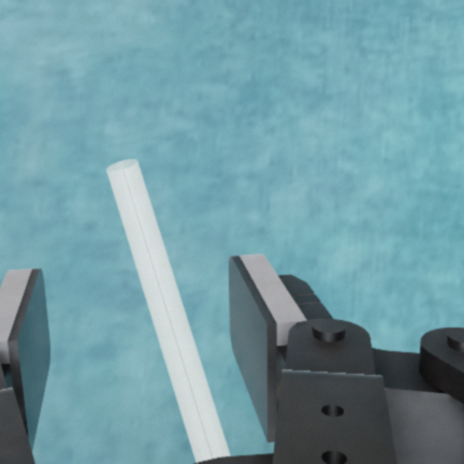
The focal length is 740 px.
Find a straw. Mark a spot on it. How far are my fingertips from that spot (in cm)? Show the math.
Where the fingertips would meet: at (139, 315), depth ≈ 15.2 cm
Straw: at (164, 316), depth ≈ 23.5 cm
Forward = object depth - fingertip depth = 23.5 - 15.2 = 8.3 cm
Right of the fingertips ≈ 0.8 cm
Down from the fingertips ≈ 1.0 cm
Straight-line distance = √(forward² + right² + down²) = √(8.3² + 0.8² + 1.0²) = 8.4 cm
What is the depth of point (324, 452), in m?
0.076
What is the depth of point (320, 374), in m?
0.091
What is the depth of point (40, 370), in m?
0.142
